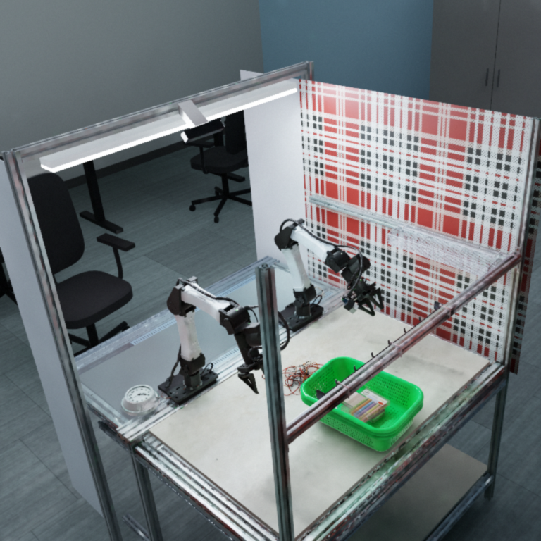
Is the point at (x=425, y=493) set back farther from the camera than the clear box near (x=364, y=403)? (yes/no) -> yes
What's the camera depth reading for the white clock near (x=137, y=399)? -> The white clock near (x=137, y=399) sits about 240 centimetres away.
How much deeper does the point at (x=59, y=435) sit in the image than the green basket near (x=381, y=444)? -> Something like 77 centimetres.
Quick one: the point at (x=317, y=332) or the point at (x=456, y=134), which is farther out from the camera? -> That's the point at (x=317, y=332).
I'd like the distance from the camera to the point at (x=178, y=377). -> I'd say 255 centimetres.
